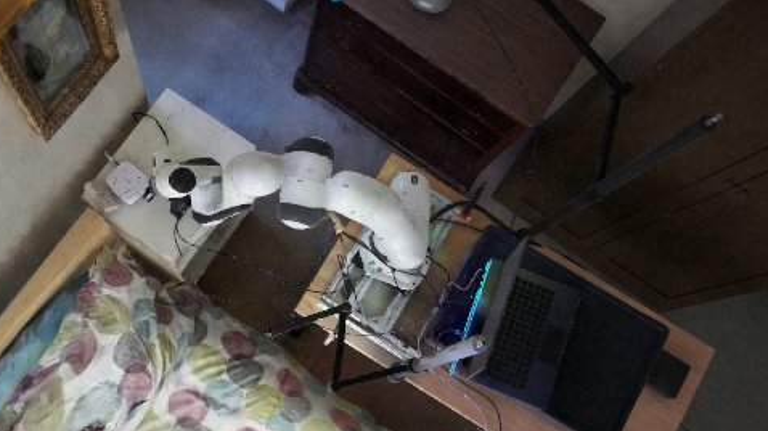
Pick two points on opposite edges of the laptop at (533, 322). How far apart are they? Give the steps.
True span: about 27.8 cm
Opposite edges: (475, 299), (568, 336)
Span in the image = sqrt((568 - 475)^2 + (336 - 299)^2) = 100 px
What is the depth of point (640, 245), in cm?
260.8
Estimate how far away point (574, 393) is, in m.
1.935
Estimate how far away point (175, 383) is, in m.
2.357
